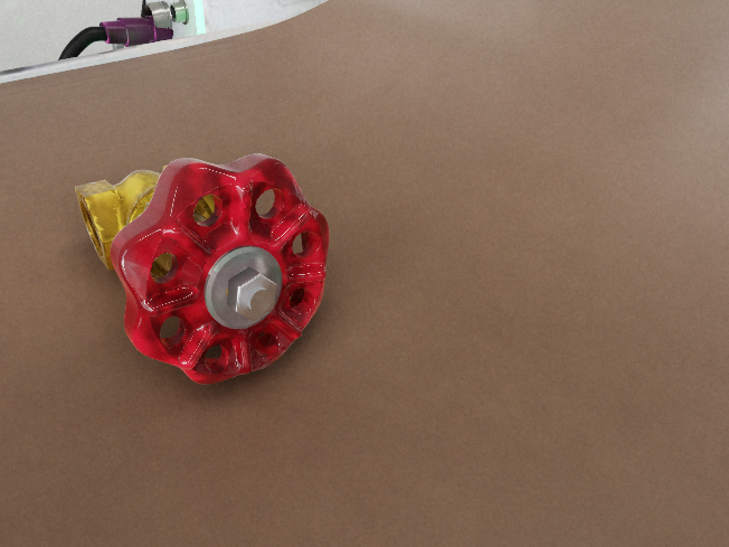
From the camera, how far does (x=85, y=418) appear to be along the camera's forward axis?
9.5 centimetres

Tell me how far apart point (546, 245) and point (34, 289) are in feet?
0.57

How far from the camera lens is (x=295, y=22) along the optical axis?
33.5cm

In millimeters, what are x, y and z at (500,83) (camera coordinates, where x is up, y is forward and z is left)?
(96, 299, -67)

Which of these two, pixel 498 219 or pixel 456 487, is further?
pixel 498 219

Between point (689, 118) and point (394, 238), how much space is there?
0.657 feet

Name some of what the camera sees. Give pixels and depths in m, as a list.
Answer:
- brass valve (200, 248): 0.087 m

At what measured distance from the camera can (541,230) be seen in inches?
7.53

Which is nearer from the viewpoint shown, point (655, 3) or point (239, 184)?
point (239, 184)

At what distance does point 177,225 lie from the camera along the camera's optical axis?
0.08 metres

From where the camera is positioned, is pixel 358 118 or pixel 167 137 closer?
pixel 167 137

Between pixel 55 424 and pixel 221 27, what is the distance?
410mm

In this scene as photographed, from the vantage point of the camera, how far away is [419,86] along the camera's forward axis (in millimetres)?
282

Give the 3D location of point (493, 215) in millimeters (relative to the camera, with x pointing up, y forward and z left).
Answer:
(18, 195, -45)

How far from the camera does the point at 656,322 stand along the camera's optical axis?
0.529ft

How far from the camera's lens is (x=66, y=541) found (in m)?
0.07

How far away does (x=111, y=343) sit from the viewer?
114 mm

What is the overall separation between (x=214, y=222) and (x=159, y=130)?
143 millimetres
